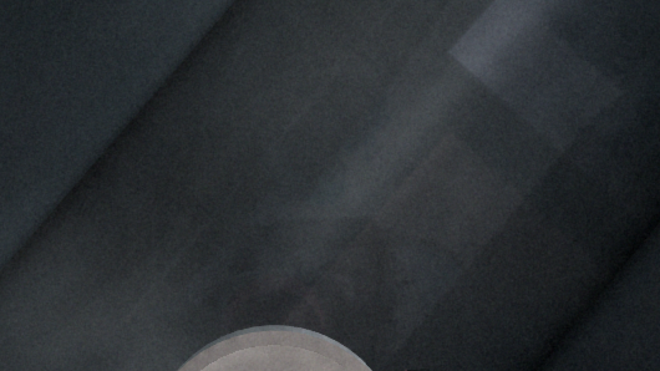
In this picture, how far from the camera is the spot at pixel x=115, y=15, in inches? Around 6.5 inches.
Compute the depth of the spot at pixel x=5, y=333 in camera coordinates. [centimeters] Depth: 22.6 centimeters.
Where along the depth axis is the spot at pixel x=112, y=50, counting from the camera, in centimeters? Roughly 17.8 centimeters.
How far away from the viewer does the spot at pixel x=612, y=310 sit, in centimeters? Close to 23.1 centimeters.
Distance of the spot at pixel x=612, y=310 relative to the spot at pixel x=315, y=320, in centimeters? Roughly 10.6 centimeters.
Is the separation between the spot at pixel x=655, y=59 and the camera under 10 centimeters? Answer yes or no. no
